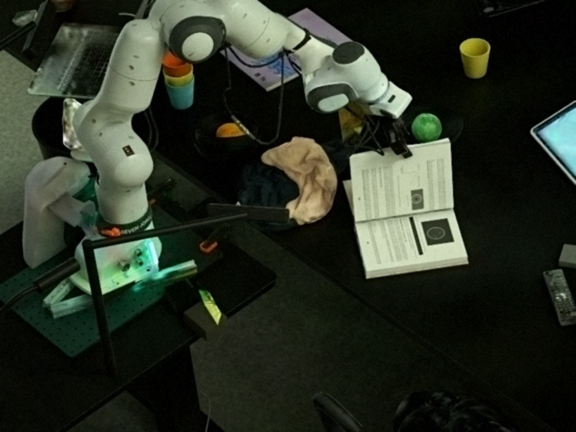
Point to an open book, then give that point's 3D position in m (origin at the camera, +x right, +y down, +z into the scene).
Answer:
(415,198), at (0.301, -0.042, 4.537)

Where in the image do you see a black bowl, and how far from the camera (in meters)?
(217, 145), 4.705 meters

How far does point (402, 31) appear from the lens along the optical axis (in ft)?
16.868

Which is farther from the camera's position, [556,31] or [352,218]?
[556,31]

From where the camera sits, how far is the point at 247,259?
4466 millimetres

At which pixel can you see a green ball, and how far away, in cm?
(429, 127), 474.4 cm

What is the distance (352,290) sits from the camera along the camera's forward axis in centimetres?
444.1

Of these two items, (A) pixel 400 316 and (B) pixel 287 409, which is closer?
(A) pixel 400 316

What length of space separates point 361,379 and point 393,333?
0.189m

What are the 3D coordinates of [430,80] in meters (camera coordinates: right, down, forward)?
(0.367, -0.350, 4.979)

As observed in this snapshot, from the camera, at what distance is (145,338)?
14.108 ft

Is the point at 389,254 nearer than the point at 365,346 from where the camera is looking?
Yes

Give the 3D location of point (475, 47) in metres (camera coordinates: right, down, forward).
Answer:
(0.483, -0.435, 4.976)

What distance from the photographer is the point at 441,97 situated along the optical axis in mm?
4927

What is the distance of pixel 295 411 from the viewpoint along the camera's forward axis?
5145 millimetres

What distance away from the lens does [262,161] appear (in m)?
4.675

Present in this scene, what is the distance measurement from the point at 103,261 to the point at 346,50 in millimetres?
720

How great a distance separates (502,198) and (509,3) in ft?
2.513

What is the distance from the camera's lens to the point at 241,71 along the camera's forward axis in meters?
5.058

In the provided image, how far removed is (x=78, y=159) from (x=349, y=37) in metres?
0.984

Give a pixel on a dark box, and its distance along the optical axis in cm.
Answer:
(197, 316), 429.2 cm

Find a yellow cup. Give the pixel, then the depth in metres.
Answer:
(470,52), 4.982 metres

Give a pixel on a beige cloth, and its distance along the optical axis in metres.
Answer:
(307, 163), 4.644 metres
